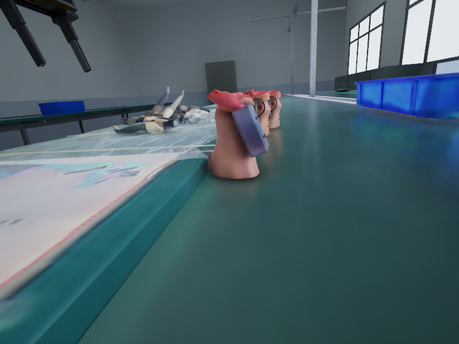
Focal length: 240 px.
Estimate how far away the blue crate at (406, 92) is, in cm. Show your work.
Physical span ~ 7.6 cm
Edge pixels: (406, 77), (409, 115)
Span in pixels = sqrt((409 - 406)**2 + (115 - 77)**2) = 38 px
Depth = focal length * physical span / span in pixels = 240 * 7.6 / 38 = 48.0 cm
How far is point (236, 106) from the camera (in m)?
0.203
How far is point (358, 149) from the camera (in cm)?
30.3
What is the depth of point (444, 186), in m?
0.181
